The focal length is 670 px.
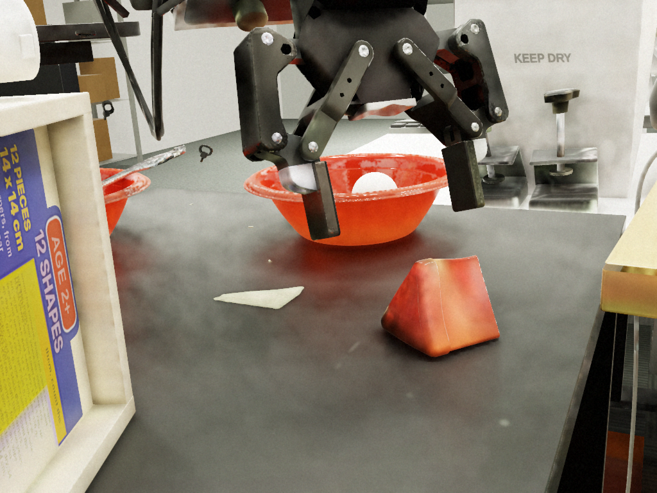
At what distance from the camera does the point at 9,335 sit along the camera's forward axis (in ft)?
0.74

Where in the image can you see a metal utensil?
(147,166)

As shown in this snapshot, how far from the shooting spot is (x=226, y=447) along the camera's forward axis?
27.0 cm

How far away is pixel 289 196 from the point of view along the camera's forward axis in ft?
1.56

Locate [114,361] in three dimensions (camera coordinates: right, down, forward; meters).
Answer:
(-0.090, 0.048, 0.283)

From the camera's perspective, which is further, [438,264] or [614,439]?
[614,439]

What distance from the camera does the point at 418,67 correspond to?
0.35 m

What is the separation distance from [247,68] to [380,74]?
0.231ft

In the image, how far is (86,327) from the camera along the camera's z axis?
27.9 centimetres

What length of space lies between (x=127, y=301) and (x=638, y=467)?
50.85 inches

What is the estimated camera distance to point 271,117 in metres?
0.32

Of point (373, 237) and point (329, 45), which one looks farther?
point (373, 237)

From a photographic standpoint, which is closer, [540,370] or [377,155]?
[540,370]

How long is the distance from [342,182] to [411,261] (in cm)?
15.5

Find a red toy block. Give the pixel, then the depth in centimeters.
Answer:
[441, 314], 33.5 centimeters

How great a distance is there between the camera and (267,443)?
0.27 metres

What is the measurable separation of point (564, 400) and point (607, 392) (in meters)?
0.74

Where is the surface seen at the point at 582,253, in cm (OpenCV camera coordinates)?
(17.8, 0.5, 47.3)

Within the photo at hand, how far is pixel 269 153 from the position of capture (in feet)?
1.06
